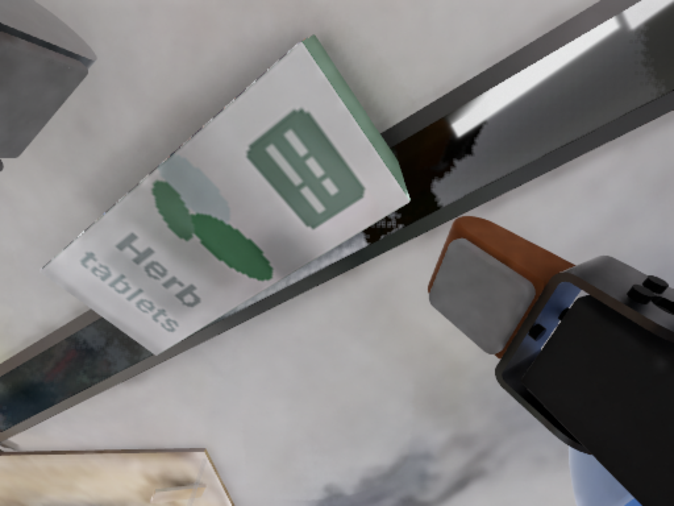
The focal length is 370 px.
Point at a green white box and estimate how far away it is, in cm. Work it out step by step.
Location: (283, 203)
Opposite edges: (175, 150), (266, 288)
Size in the image = √((266 - 175)² + (288 - 150)²) = 165 px
Real size ≈ 5.7 cm
Depth = focal length · real size / size in the image = 370 · 5.7 / 165 = 12.8 cm
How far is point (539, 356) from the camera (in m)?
0.087
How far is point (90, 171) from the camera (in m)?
0.159
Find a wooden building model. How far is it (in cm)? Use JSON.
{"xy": [65, 455], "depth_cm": 27.8}
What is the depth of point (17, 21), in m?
0.062
